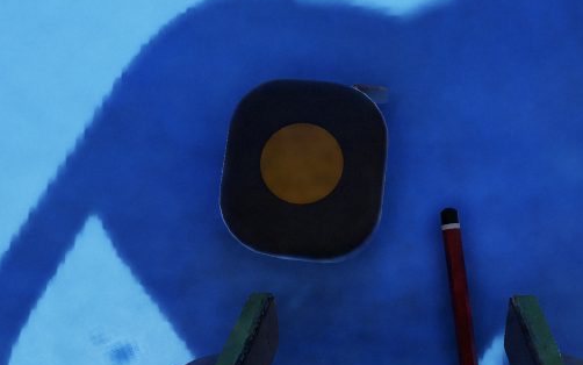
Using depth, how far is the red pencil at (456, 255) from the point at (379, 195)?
4.4 centimeters
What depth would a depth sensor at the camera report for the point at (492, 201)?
17.1 centimeters
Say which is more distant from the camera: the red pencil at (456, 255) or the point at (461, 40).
the point at (461, 40)
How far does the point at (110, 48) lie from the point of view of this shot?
21.8 centimeters
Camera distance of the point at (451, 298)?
16.4 centimeters
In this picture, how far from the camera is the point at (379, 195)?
15.3 centimeters
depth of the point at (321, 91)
16.3 centimeters
